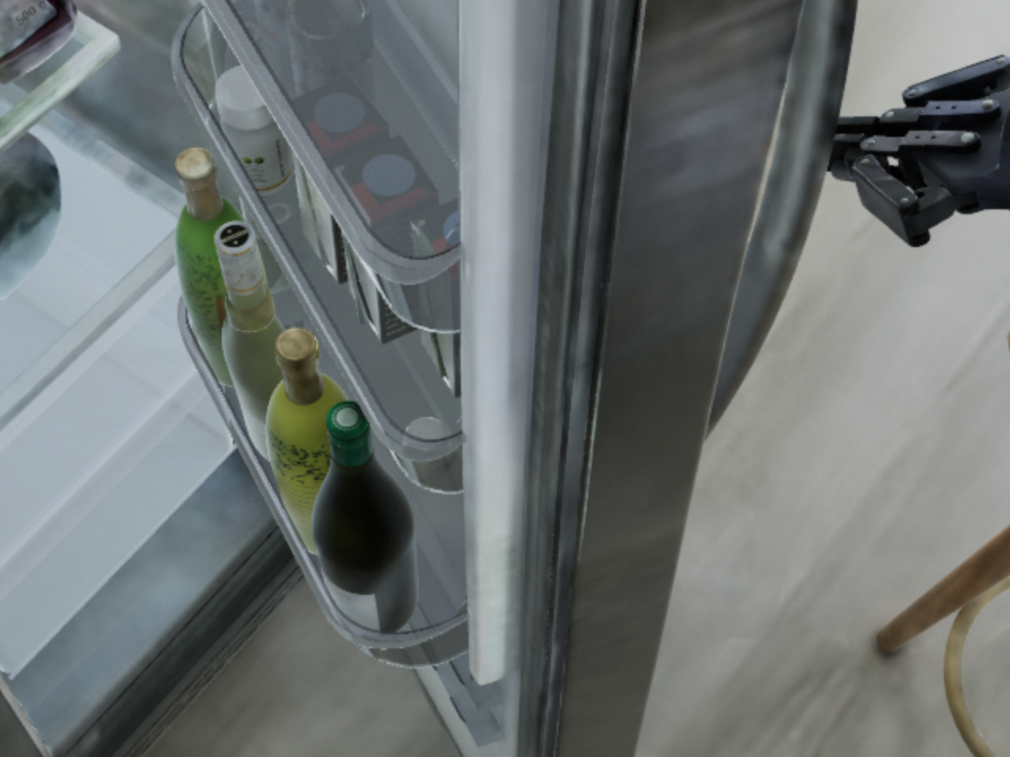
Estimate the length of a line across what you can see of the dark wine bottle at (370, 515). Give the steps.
True size ≈ 7.3 cm
Endpoints: (311, 519), (413, 513)
Size in the image = √((413 − 311)² + (519 − 513)²) = 102 px
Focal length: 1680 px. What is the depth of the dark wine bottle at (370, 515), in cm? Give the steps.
Depth = focal length × true size / size in the image = 1680 × 7.3 / 102 = 120.2 cm
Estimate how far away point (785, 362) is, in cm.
220.3
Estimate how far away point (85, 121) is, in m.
1.653
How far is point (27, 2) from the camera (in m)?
1.379
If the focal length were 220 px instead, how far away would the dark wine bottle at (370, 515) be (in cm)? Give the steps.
Depth = focal length × true size / size in the image = 220 × 7.3 / 102 = 15.7 cm
